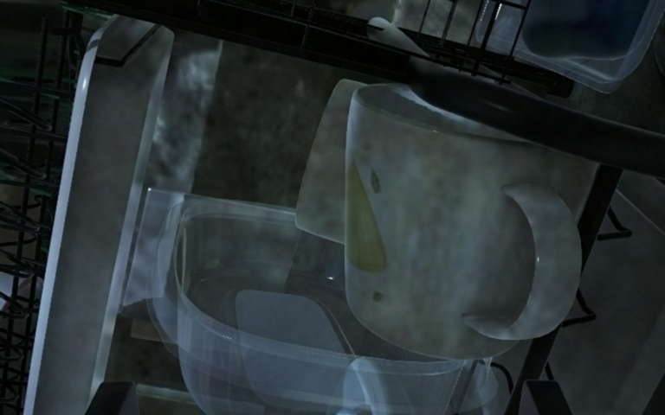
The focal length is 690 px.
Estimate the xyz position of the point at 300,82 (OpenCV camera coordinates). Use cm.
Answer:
(-2.3, -9.0, 49.6)

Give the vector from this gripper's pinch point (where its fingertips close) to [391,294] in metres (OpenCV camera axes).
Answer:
(0.026, -0.005, 0.118)

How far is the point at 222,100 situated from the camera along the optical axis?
498 mm

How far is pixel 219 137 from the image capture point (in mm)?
508

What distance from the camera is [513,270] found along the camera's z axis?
10.67 inches

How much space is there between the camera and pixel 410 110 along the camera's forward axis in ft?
1.126

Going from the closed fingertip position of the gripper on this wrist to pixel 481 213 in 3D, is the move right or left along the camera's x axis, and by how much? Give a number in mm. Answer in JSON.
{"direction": "right", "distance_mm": 57}

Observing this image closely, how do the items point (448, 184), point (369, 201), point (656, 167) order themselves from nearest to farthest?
point (656, 167) → point (448, 184) → point (369, 201)

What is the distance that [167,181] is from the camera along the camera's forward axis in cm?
51.9

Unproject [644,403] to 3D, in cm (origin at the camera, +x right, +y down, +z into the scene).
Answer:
(11.4, 7.2, 25.3)

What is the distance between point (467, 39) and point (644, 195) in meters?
0.243

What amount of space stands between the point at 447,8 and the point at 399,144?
256mm

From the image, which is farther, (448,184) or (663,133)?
(663,133)

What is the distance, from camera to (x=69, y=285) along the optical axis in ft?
0.935

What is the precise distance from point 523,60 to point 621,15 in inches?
9.22

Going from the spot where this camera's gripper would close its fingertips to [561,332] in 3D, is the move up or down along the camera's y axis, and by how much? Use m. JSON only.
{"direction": "down", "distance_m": 0.022}

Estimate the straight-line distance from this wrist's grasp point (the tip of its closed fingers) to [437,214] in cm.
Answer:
10.9

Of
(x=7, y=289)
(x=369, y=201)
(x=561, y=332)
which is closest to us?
(x=369, y=201)

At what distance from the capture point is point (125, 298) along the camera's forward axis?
21.60 inches

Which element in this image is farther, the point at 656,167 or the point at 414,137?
the point at 414,137

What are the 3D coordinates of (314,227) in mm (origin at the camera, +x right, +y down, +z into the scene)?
(-10, 12, 403)

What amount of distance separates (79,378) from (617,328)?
23.8cm

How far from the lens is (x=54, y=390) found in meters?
0.303

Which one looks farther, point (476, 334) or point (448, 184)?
point (476, 334)

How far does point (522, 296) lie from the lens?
282mm

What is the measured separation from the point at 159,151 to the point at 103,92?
256 millimetres

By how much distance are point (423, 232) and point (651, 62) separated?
20.6 centimetres
